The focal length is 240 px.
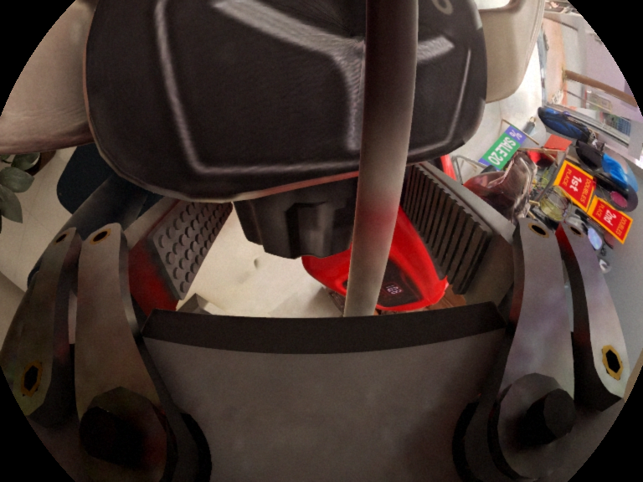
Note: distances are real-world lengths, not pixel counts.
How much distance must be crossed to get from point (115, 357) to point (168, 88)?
0.033m

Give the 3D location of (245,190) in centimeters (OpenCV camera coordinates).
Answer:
(-1.3, -0.8, 3.7)

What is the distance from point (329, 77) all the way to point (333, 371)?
41mm

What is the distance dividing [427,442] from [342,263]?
0.365 m

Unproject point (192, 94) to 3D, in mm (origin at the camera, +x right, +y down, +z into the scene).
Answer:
(-18, -20, 25)

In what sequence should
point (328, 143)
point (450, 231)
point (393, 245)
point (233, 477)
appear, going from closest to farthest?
point (233, 477) < point (328, 143) < point (450, 231) < point (393, 245)

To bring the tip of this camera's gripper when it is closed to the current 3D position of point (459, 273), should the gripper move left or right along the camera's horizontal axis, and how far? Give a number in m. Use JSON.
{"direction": "right", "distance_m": 0.039}

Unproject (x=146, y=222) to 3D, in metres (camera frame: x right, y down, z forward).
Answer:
(-0.044, -0.005, 0.048)

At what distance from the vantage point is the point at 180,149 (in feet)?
0.094

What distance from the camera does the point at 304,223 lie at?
0.073 meters

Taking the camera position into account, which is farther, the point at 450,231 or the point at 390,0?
the point at 450,231

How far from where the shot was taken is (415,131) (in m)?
0.046

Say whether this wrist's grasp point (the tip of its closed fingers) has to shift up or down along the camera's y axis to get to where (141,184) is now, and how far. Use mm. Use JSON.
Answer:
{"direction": "down", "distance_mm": 19}

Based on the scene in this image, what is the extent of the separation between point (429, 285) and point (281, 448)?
495 millimetres

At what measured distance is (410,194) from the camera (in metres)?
0.092

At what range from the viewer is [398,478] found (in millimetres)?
12

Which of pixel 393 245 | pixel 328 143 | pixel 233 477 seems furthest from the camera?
pixel 393 245

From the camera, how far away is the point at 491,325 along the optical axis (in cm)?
2.5

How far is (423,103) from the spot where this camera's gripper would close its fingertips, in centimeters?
6.5

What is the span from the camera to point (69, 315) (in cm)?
17.3

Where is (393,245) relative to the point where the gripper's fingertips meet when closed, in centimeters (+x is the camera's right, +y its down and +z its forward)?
(10.3, 3.5, 22.3)

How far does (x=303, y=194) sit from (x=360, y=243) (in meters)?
0.028

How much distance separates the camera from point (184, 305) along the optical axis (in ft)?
4.088

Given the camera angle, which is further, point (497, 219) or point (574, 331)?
point (497, 219)

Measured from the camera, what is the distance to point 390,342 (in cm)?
2.5

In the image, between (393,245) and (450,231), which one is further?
(393,245)
